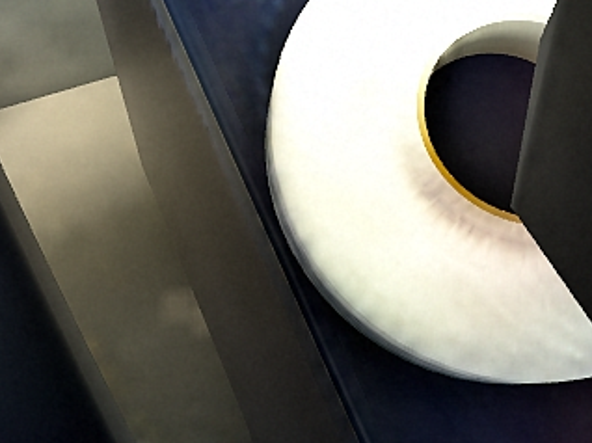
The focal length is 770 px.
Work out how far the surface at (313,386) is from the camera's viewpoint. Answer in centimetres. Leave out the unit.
20

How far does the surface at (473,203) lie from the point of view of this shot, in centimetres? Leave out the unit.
14

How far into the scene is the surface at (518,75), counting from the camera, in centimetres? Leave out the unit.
16

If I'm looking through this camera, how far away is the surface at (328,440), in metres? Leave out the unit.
0.22

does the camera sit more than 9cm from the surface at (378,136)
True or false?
true

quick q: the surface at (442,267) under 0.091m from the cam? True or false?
false

